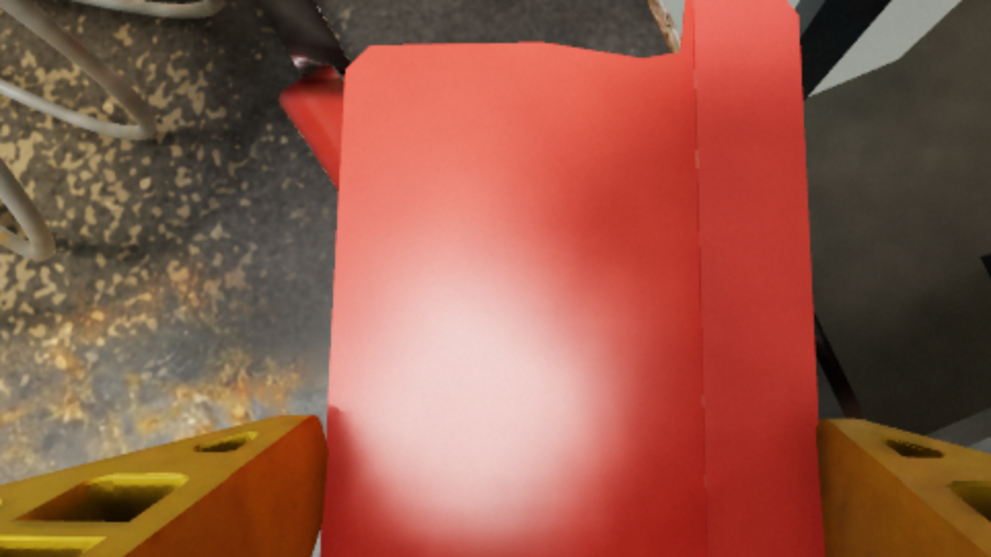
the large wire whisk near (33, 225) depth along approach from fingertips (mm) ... 89
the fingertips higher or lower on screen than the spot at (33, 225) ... lower
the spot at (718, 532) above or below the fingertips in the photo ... below
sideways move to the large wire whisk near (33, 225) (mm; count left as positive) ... 152
